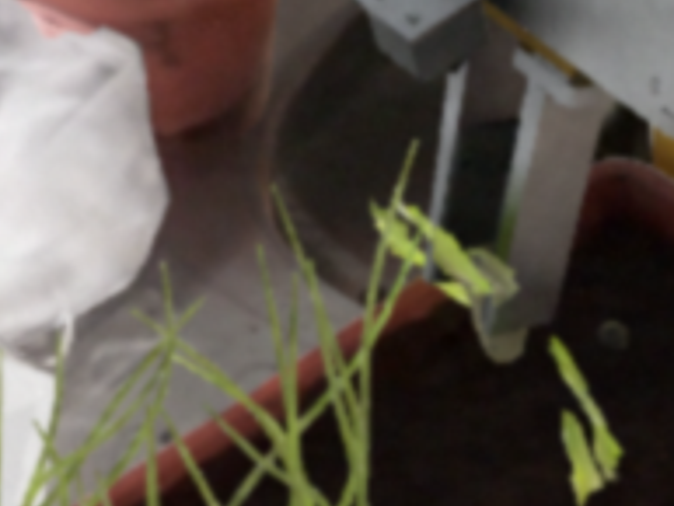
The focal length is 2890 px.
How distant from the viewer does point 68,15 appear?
42.31 inches

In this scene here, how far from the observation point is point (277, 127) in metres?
1.17

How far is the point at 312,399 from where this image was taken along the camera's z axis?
0.88 m

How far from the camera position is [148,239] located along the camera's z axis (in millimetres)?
1065

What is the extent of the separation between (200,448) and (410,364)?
83 millimetres

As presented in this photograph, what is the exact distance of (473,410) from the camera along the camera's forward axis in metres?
0.88

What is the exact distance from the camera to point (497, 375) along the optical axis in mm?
891

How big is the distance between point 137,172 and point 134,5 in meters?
0.06

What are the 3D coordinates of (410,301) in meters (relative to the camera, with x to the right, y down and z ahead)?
(0.023, 0.015, 0.893)

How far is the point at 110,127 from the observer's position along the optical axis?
1.06 metres

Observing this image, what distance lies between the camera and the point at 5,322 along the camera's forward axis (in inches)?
40.28

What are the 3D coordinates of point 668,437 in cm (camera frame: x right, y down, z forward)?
(9.9, 5.5, 86.4)

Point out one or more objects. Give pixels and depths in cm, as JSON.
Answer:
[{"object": "lettuce seedling", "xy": [476, 280], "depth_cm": 82.3}]
